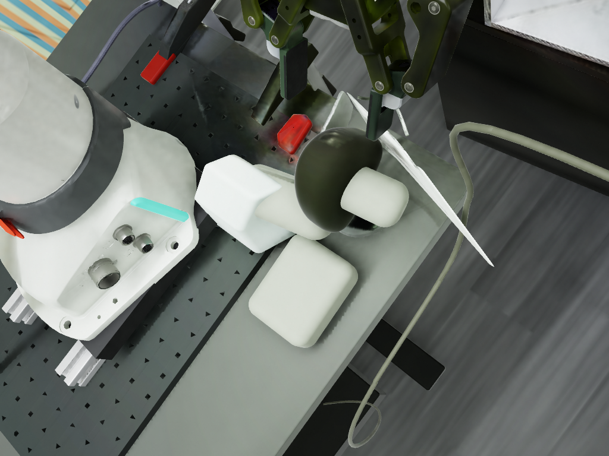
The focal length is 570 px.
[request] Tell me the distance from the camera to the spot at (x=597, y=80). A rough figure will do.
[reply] Around 96cm
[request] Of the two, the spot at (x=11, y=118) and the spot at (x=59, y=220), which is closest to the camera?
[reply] The spot at (x=11, y=118)
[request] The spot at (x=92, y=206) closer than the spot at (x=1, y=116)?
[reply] No
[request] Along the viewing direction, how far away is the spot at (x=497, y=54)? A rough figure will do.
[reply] Around 108cm
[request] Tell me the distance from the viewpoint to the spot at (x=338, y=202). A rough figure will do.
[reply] Around 41cm
